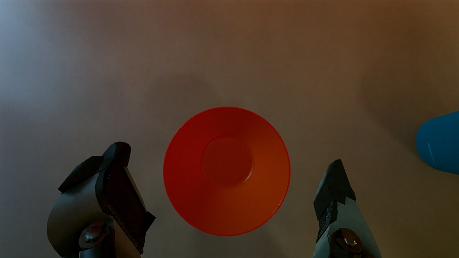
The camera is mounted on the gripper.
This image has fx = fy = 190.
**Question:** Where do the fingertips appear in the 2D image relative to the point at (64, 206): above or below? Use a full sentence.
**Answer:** In the 2D image, the fingertips are above the point at (64, 206).

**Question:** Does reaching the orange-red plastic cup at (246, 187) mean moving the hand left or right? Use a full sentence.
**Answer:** From the hand's current position, the orange-red plastic cup at (246, 187) is to the right.

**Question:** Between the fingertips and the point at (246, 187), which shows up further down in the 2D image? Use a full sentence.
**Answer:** In the 2D image, the point at (246, 187) appears further down.

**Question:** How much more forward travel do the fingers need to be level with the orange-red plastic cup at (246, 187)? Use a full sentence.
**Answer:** Looking down the gripper's axis, the fingertips are behind the orange-red plastic cup at (246, 187) by 2.0 centimetres.

